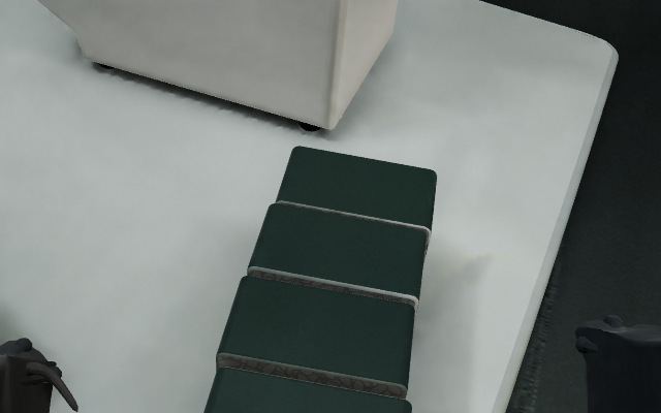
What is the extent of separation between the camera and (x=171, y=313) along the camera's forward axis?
0.650 ft

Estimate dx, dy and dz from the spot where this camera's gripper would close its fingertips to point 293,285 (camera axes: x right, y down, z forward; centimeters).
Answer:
(-0.7, -0.4, 7.4)

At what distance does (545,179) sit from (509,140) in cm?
2.0

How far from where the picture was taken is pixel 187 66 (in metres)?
0.25

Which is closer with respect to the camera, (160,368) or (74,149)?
(160,368)

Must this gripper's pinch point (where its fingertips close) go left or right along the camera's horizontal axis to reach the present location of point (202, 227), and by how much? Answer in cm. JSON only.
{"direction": "left", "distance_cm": 3.5}

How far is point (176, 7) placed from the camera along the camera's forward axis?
239 mm

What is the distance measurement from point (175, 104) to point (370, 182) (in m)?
0.10

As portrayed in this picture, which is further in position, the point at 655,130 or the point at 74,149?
the point at 655,130

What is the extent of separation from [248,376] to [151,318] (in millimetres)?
62

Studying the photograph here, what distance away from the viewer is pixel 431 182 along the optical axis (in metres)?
0.19

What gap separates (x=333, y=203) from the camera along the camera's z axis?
180 mm

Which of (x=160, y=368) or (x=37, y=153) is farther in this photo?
(x=37, y=153)

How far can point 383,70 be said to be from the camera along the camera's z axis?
0.941 ft

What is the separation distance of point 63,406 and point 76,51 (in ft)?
0.47

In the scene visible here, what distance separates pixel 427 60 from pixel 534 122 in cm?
4.9

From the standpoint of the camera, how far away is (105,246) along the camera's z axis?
0.21 m

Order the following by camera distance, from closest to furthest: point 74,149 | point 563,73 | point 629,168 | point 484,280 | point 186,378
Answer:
1. point 186,378
2. point 484,280
3. point 74,149
4. point 629,168
5. point 563,73

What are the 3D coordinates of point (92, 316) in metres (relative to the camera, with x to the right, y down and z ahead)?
(-0.059, 0.027, 0.195)

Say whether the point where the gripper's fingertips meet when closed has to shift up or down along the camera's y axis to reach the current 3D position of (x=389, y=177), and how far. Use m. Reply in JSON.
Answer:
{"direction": "up", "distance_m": 0.027}

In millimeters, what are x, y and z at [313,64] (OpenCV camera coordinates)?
(-5, -42, 235)

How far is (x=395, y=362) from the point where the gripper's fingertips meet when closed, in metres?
0.06

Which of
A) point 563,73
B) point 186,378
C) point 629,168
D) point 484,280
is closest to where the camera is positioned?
point 186,378

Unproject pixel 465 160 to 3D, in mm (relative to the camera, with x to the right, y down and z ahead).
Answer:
(43, -15, 253)

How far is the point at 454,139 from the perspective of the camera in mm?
260

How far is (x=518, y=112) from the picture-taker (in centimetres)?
27.5
